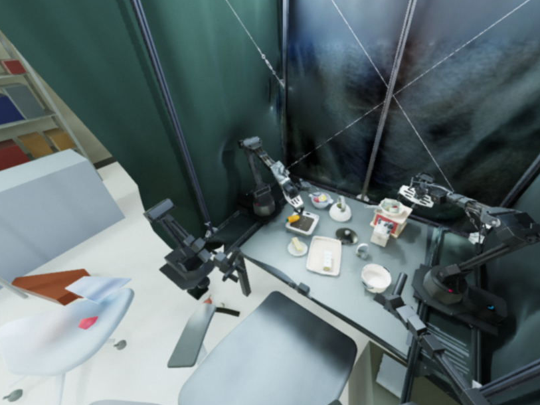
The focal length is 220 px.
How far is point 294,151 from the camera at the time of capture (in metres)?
1.530

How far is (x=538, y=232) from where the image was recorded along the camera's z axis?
0.552m

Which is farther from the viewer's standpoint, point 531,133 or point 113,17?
point 531,133

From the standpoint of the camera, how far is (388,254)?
1.068 meters

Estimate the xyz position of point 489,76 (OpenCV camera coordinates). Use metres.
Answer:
(0.823, -0.471, 0.777)

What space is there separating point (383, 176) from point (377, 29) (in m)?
0.705

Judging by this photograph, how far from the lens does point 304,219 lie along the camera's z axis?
1249 mm

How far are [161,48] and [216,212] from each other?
75.1cm

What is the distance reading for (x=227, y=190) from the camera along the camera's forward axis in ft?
4.138

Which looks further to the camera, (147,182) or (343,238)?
(343,238)

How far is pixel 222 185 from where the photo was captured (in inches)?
47.59

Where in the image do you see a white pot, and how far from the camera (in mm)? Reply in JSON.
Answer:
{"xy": [373, 272], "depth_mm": 989}

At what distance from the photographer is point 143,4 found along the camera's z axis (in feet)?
2.203

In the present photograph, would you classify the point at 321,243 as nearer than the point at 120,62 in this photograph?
No

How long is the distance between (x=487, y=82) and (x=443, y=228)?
2.313 feet

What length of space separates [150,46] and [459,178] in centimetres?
136.7

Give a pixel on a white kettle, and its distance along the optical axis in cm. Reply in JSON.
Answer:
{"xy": [339, 212], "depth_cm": 124.3}

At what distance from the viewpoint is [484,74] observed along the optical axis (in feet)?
2.563

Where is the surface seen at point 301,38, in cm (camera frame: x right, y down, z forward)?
(16.7, -84.1, 110.6)

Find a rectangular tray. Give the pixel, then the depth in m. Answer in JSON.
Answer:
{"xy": [317, 251], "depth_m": 1.110}
